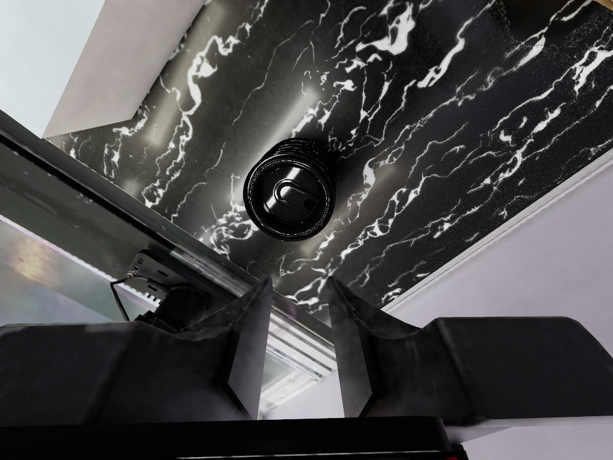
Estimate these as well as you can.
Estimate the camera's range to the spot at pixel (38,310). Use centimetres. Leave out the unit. 48.1
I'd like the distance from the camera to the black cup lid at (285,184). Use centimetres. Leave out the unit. 25.9
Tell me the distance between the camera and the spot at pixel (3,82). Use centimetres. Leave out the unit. 18.4
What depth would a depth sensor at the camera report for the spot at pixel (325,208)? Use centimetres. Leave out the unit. 24.9
